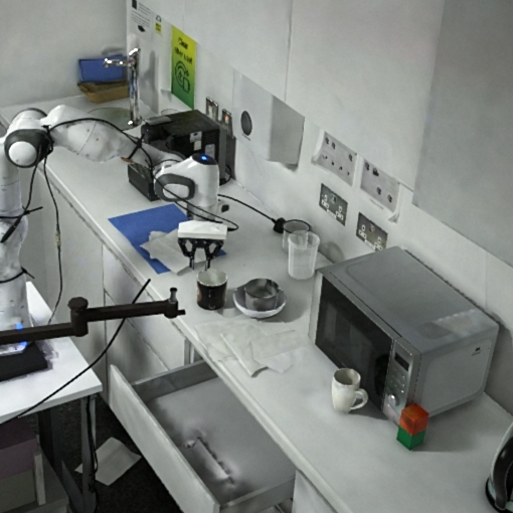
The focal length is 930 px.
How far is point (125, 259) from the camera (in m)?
2.979
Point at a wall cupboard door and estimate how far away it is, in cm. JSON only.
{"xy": [253, 14], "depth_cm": 255.2}
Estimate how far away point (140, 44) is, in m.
3.910
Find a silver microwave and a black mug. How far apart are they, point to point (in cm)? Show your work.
Silver microwave: pixel (421, 362), depth ≈ 227.9 cm
Black mug: pixel (214, 291), depth ≈ 270.9 cm
Gap in the image plane ≈ 57.7 cm
Depth gap = 270.9 - 227.9 = 43.0 cm
Total distance = √(gap in the image plane² + depth gap²) = √(57.7² + 43.0²) = 72.0 cm
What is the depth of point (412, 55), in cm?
203.7
